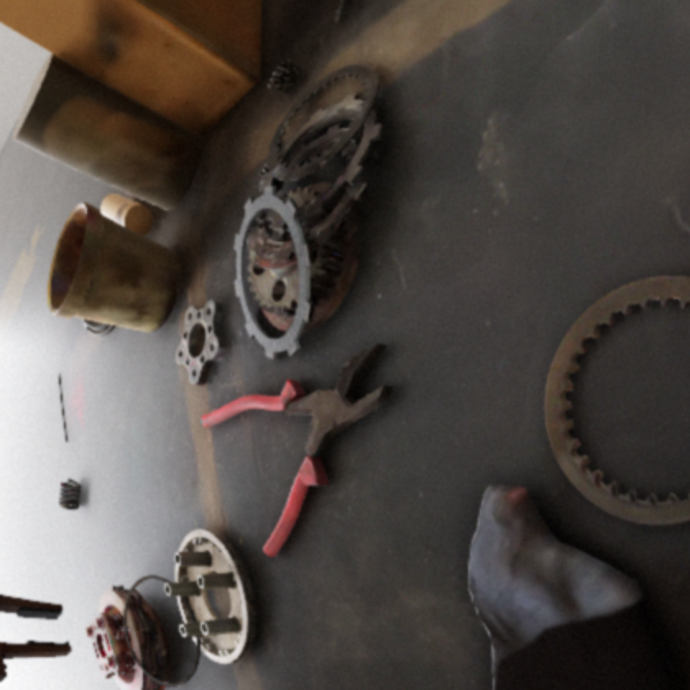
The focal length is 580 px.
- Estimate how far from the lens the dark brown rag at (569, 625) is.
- roughly 0.223 m
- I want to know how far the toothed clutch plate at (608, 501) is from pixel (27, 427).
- roughly 0.971 m
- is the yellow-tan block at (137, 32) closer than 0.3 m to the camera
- no
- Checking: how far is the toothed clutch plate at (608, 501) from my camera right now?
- roughly 0.233 m
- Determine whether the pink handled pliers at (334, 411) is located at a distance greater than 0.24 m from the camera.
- yes
